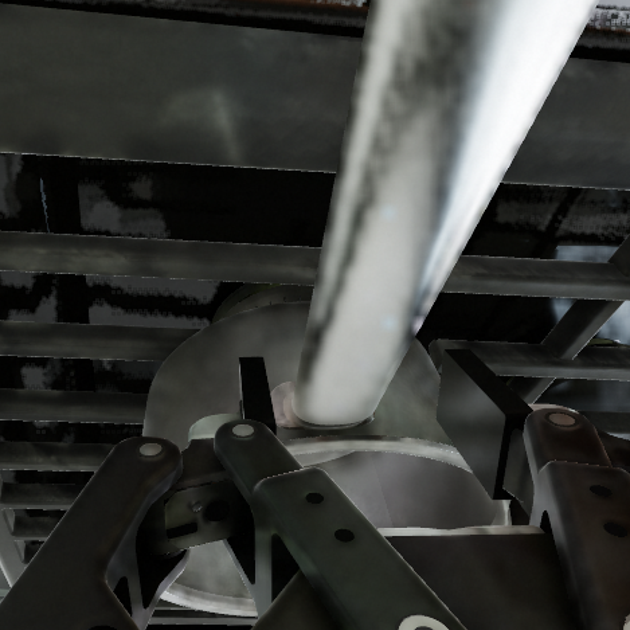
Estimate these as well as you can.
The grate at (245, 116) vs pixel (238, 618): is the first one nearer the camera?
Yes
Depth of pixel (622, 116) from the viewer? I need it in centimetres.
The depth of pixel (622, 116) is 20.6 centimetres.
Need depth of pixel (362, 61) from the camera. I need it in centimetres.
In this image, the depth of pixel (362, 61) is roughly 8.4 centimetres.
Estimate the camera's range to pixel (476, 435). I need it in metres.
Measured from the camera, pixel (476, 435) is 0.150 metres away.
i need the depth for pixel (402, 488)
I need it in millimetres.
The estimated depth of pixel (402, 488) from the camera is 298 millimetres.
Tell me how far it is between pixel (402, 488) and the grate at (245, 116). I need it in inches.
Measured point to point, pixel (402, 488) and the grate at (245, 116) are 7.7 inches apart.
